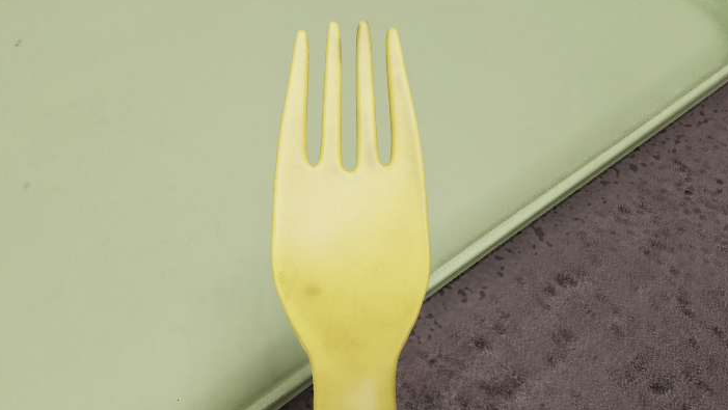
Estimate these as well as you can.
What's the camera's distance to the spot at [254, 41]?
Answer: 31.6 cm.
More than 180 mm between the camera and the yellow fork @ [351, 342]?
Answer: No.
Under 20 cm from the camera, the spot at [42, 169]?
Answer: No.
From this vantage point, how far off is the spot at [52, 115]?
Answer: 28.4 cm.
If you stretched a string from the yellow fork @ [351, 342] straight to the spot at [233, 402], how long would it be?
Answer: 11.6 cm.
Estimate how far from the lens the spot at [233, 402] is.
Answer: 23.0 cm.
